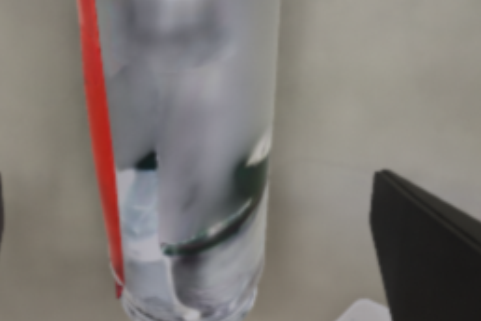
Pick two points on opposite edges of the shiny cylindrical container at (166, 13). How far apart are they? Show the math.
Real size ≈ 4.8 cm
Edge pixels: (91, 138), (272, 138)
Size in pixels = 272 − 91 = 181 px
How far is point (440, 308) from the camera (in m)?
0.077
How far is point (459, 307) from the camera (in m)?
0.072
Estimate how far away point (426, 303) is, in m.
0.081
